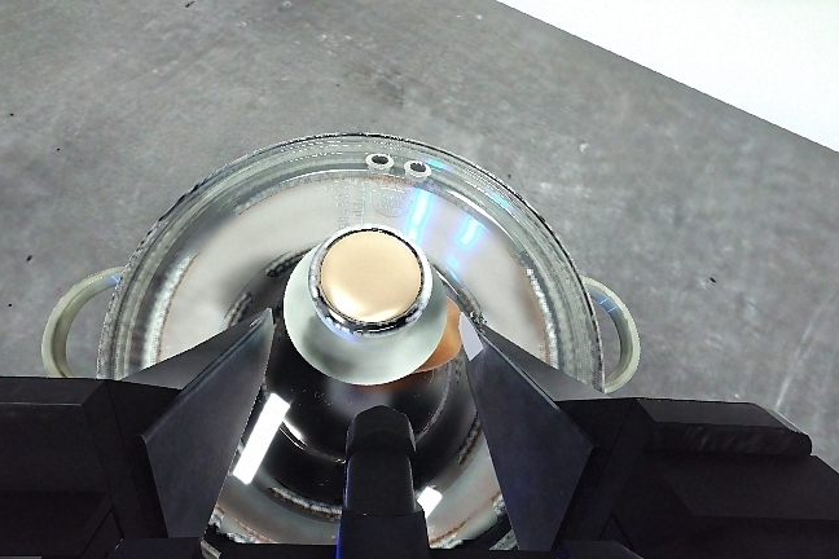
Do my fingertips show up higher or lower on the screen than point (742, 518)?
higher
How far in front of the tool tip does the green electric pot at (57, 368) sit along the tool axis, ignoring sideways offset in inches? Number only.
1.3
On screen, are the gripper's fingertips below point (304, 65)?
yes
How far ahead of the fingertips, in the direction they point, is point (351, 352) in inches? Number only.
0.4
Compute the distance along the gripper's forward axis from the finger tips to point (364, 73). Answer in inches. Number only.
15.9
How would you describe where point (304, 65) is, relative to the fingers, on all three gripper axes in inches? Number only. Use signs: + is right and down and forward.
-3.0, -4.6, 16.0
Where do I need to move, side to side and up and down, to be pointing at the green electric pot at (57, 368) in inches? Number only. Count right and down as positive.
-5.8, 1.6
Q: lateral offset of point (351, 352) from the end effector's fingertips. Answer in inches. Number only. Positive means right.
-0.3
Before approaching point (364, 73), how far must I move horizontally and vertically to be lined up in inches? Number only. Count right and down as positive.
-0.3, -4.2
